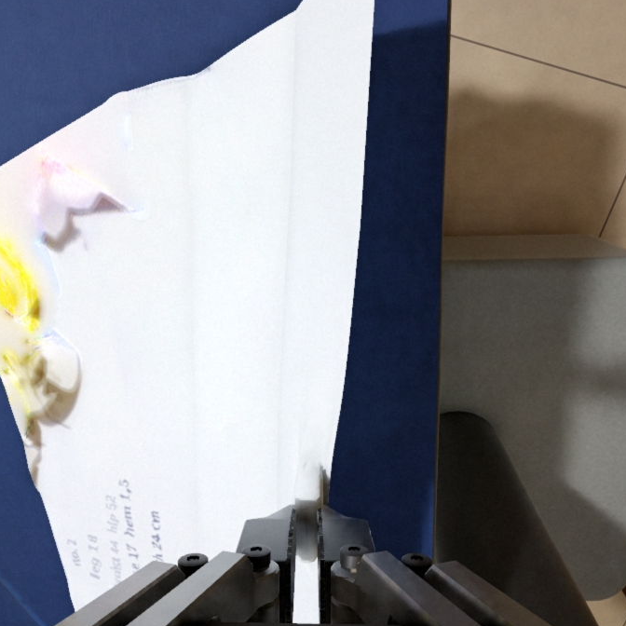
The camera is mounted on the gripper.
Pixel x=453, y=166 lies at roughly 96 cm from the camera.
Along the camera's viewing axis, pixel x=215, y=199 is 23 cm out.
Checking pixel x=437, y=364 against pixel x=481, y=422, the farther from the camera turns out to be pixel x=481, y=422.
